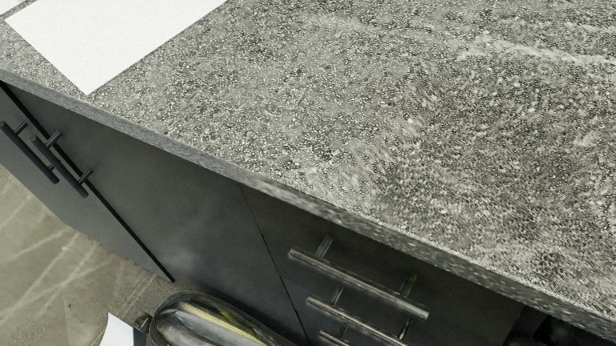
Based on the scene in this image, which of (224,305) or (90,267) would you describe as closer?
(224,305)

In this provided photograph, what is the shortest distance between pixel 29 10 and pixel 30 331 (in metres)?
1.004

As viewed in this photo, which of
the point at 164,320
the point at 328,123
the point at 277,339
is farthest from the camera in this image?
the point at 164,320

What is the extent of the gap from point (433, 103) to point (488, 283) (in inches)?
7.09

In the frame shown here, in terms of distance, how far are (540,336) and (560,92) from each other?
29.1cm

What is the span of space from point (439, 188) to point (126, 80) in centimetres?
36.6

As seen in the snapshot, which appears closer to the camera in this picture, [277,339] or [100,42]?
[100,42]

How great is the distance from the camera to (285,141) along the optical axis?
49.6cm

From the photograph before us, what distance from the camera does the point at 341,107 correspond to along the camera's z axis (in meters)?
0.511

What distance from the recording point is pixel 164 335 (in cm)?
106.3

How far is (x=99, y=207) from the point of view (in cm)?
100.6

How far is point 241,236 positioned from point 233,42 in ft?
0.876

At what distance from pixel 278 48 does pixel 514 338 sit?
402 millimetres

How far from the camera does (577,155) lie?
1.455ft

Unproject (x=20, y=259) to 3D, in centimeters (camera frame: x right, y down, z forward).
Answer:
(-84.1, 25.2, 149.5)

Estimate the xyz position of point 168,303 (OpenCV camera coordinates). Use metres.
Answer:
(-0.297, 0.280, 1.091)

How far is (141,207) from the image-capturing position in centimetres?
86.4

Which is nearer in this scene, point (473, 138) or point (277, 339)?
point (473, 138)

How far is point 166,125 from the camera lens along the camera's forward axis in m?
0.529

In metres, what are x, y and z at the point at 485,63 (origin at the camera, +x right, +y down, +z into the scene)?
(0.181, -0.111, 0.519)

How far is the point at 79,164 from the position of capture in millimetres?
855

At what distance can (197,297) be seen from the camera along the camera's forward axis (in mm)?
1080

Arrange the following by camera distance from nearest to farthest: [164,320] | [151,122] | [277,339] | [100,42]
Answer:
[151,122] → [100,42] → [277,339] → [164,320]
